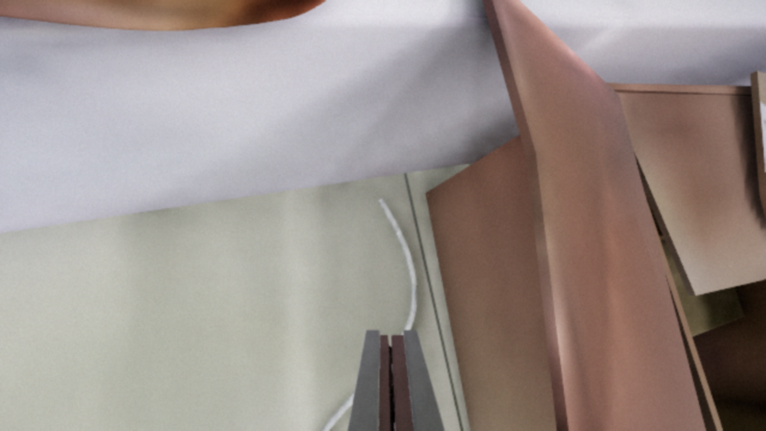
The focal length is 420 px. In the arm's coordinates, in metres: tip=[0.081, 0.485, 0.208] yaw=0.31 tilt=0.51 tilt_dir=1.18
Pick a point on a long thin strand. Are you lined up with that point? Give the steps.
Long thin strand: pixel (413, 315)
Going straight down, the gripper lands at: (309, 337)
Offset right in the picture ≈ 0.057 m
Offset up in the picture ≈ 0.010 m
Picture right, in the arm's axes = (cos(yaw), sin(yaw)) = (cos(0.31), sin(0.31)) = (0.952, 0.305)
Picture up, in the arm's axes = (-sin(yaw), cos(yaw)) = (-0.305, 0.952)
Move = offset right × picture right + offset up × picture up = 0.057 × (0.952, 0.305) + 0.010 × (-0.305, 0.952) = (0.051, 0.027) m
Goal = tip + move = (0.081, 0.485) + (0.051, 0.027) = (0.132, 0.512) m
Length of the move = √(0.051² + 0.027²) = 0.058 m
Lined up (within 0.02 m)? 0.058 ≥ 0.02, so no
